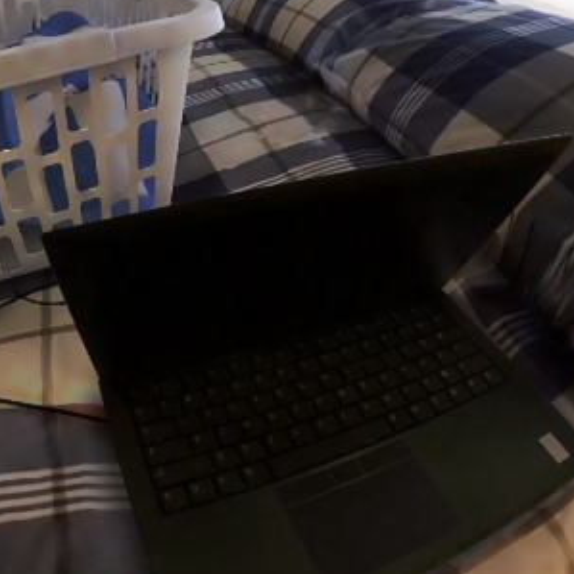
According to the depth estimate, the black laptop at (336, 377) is 0.402 meters from the camera.
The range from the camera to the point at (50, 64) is 0.319 meters.
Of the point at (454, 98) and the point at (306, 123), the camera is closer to the point at (454, 98).
